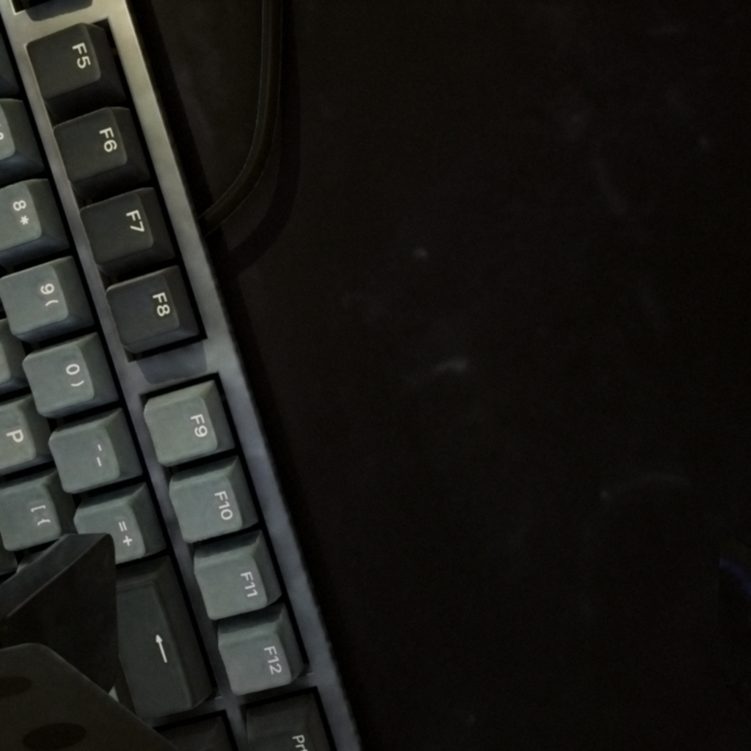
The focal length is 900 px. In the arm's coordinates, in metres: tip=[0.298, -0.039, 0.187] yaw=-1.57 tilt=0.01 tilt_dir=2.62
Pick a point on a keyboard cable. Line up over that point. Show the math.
Keyboard cable: pixel (273, 70)
Going straight down, the gripper lands at: (398, 464)
Offset right in the image ≈ -0.032 m
Offset up in the image ≈ 0.101 m
Image right, in the arm's axes = (cos(yaw), sin(yaw)) = (cos(-1.57), sin(-1.57)) = (0.001, -1.000)
Image up, in the arm's axes = (-sin(yaw), cos(yaw)) = (1.000, 0.001)
Move = offset right × image right + offset up × image up = -0.032 × (0.001, -1.000) + 0.101 × (1.000, 0.001) = (0.101, 0.032) m
Goal = tip + move = (0.298, -0.039) + (0.101, 0.032) = (0.399, -0.007) m
Length of the move = √(0.101² + 0.032²) = 0.106 m
Lined up before the move (within 0.02 m)? 0.106 ≥ 0.02, so no
